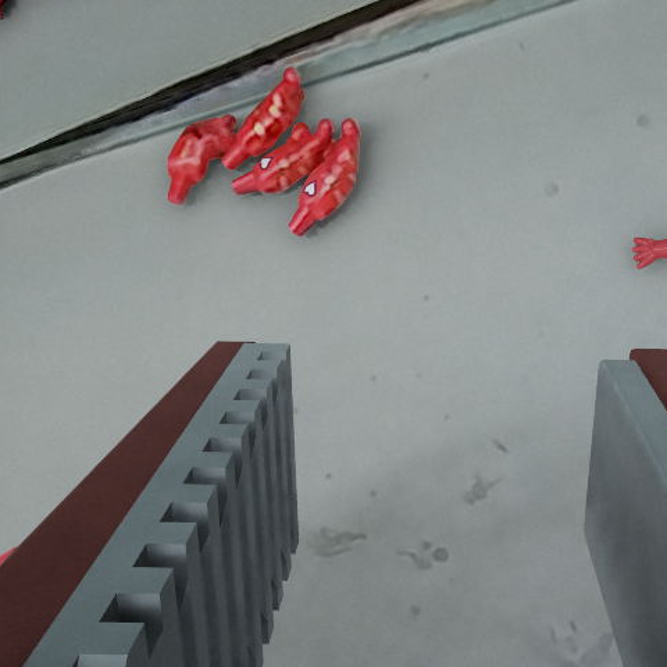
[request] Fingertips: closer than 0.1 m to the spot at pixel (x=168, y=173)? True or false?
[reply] False
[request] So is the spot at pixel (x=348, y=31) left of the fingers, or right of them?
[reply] Looks like left.
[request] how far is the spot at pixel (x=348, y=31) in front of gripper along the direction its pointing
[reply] I'd say 25 cm.
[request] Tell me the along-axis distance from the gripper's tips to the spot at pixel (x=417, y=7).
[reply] The spot at pixel (x=417, y=7): 24 cm.
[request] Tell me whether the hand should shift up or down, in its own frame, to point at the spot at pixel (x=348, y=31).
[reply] In the gripper frame, pointing straight at the spot at pixel (x=348, y=31) requires the gripper to move up.
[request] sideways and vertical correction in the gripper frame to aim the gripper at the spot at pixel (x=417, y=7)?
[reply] Shift 1 cm to the left and 5 cm up.
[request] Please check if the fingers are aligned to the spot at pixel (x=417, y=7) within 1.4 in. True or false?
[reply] False
